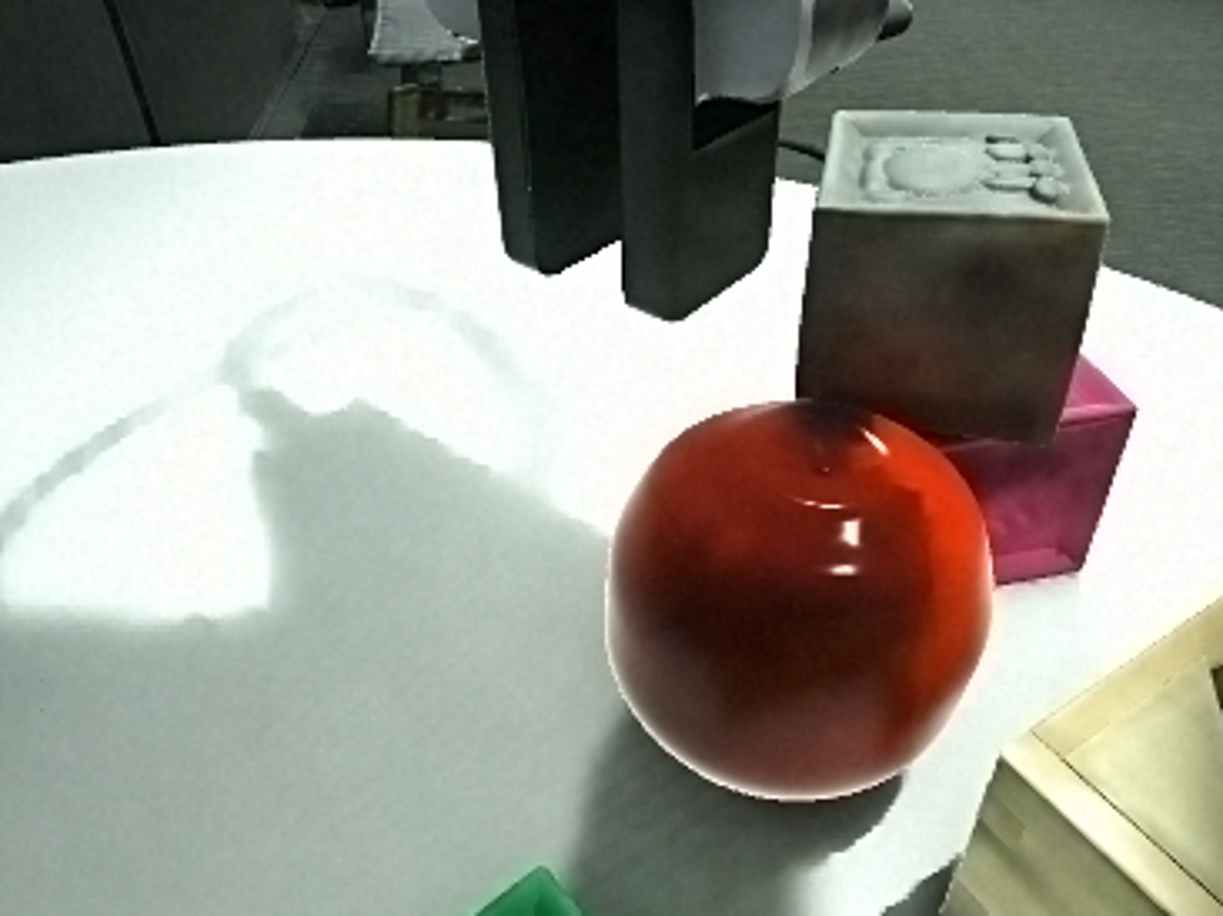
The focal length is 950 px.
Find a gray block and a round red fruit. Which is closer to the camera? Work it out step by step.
Gray block: pixel (943, 249), depth ≈ 18.9 cm
Round red fruit: pixel (850, 616), depth ≈ 15.6 cm
Depths: 15.6 < 18.9
Closer: round red fruit
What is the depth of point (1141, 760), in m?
0.147
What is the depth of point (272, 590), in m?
0.251
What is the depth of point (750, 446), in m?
0.179
